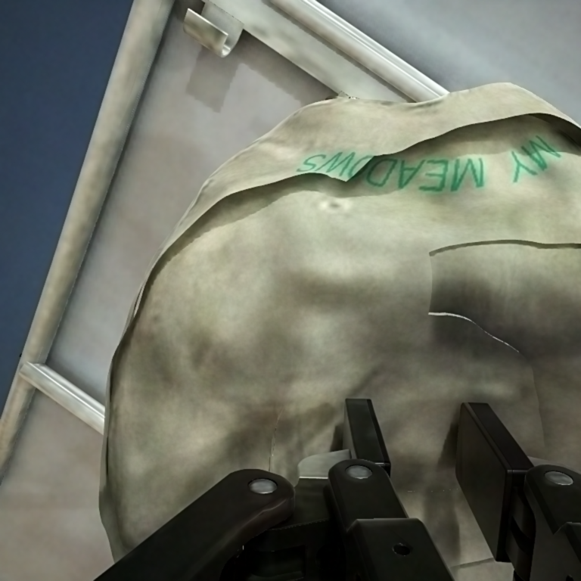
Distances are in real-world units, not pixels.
The straight-line distance between point (262, 104) and point (364, 300) is 20.1 centimetres.
In this photo, of point (262, 104) and point (551, 361), the more distant one is point (262, 104).
The distance from the camera to point (279, 324) comes out to 16.0 centimetres.
The camera is separated from point (393, 399) by 16.9 centimetres.
